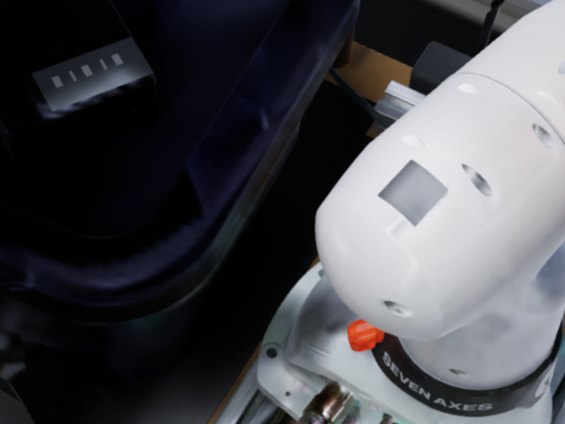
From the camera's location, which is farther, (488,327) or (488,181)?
(488,327)

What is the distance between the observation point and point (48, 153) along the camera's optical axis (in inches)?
40.12

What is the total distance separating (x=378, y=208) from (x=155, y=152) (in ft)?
1.09

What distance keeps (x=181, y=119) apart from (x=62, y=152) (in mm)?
90

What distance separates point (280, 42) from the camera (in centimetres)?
106.6

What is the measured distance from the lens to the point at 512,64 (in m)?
0.78

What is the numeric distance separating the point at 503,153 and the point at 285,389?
0.40 metres

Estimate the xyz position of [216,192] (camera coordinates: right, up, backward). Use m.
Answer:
(-0.044, 0.013, -0.990)

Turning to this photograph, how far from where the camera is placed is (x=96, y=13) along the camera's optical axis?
1.05 metres

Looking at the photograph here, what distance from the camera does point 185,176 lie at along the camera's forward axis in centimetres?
99.7

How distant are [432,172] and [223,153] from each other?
0.965 ft

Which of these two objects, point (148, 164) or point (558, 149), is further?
point (148, 164)

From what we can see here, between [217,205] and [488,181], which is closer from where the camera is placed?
[488,181]

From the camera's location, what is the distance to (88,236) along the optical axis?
97.0cm

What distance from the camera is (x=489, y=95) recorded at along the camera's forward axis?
0.77 m

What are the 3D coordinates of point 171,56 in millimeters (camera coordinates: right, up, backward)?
(-83, 116, -1087)

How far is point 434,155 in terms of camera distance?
745 millimetres
